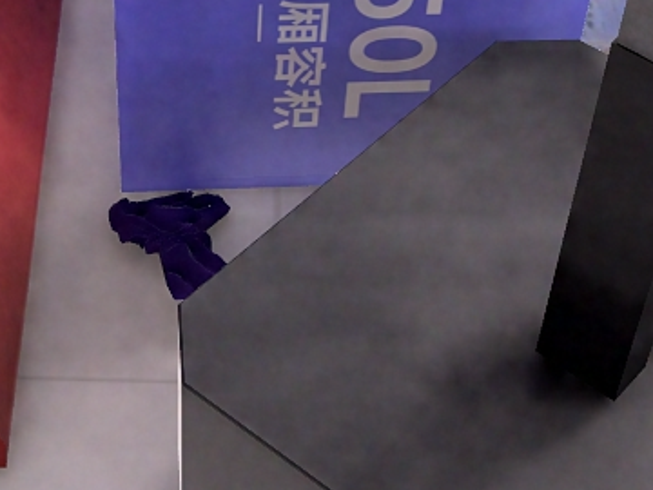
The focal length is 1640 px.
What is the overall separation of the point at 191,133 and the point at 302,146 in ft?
0.415

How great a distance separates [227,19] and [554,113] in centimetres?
34.7

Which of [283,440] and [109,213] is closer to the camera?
[283,440]

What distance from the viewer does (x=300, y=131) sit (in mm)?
1821

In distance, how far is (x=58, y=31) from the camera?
2037 mm

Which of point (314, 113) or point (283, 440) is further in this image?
point (314, 113)

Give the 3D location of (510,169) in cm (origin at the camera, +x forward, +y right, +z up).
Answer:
(157.6, 17.5, 7.2)

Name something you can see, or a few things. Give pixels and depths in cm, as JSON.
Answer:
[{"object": "dark purple cloth", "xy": [164, 225], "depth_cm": 179.0}]

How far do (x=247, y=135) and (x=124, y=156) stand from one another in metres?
0.140

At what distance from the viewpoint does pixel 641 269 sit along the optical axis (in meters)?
1.284

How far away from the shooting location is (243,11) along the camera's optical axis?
1684 mm

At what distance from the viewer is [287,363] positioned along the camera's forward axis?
4.598ft

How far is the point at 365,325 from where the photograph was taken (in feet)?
4.708

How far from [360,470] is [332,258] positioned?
0.229 m

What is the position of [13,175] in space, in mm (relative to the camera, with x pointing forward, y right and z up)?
(1750, -335, 75)

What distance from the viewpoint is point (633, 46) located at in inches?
45.75

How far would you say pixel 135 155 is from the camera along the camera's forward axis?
1820 millimetres
